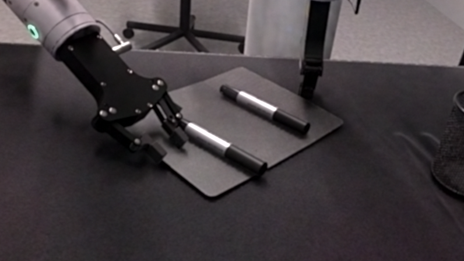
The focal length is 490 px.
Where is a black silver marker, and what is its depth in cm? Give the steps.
Pixel: (266, 108)
Opposite edges: (237, 95), (309, 130)
Size in the image = sqrt((309 - 237)^2 + (130 - 95)^2) = 80 px
Physical size ≈ 10.5 cm
Depth = focal length * physical size / size in the image = 490 * 10.5 / 80 = 64.3 cm
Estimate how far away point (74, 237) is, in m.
0.421
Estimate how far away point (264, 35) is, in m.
0.882
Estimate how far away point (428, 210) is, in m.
0.527
